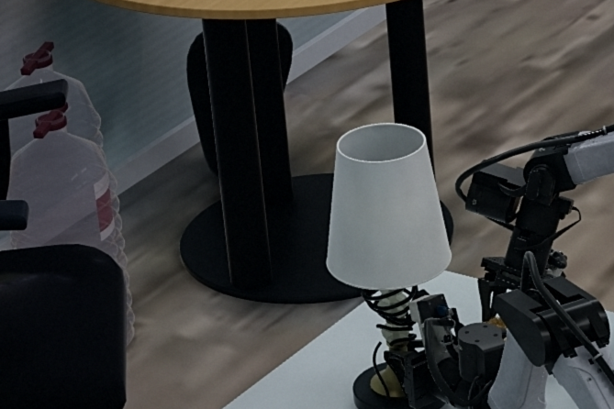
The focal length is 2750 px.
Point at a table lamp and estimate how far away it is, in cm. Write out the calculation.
Location: (369, 214)
Edges: (382, 335), (400, 123)
Size in pixels = √((400 − 382)² + (335 − 123)²) = 213 px
Real size ≈ 28.8 cm
Depth = focal length × real size ÷ size in pixels = 2750 × 28.8 ÷ 213 = 371.8 cm
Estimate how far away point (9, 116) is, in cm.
475.6
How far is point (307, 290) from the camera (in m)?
5.61
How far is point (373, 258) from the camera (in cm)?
352.8
